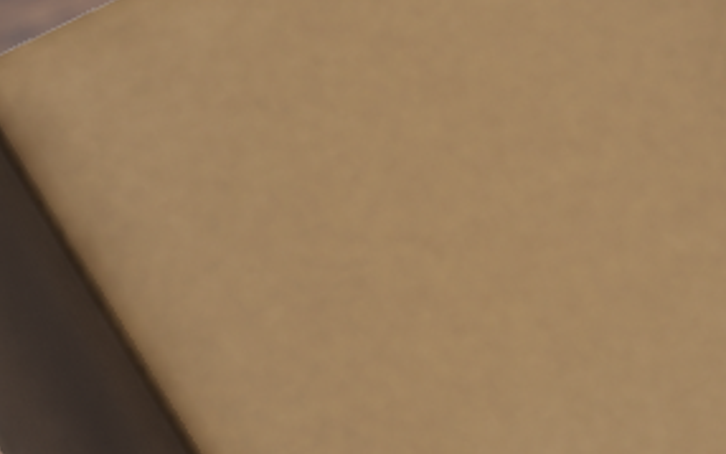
| pixel column 260, row 275 observed depth | 20 cm |
| pixel column 54, row 46 camera depth | 21 cm |
| pixel column 536, row 36 observed depth | 21 cm |
| pixel column 272, row 270 camera distance | 20 cm |
| camera-to-pixel column 470, row 115 distance | 21 cm |
| direct distance pixel column 536, row 36–pixel column 227, row 173 | 2 cm |
| viewer distance to pixel column 227, row 173 | 20 cm |
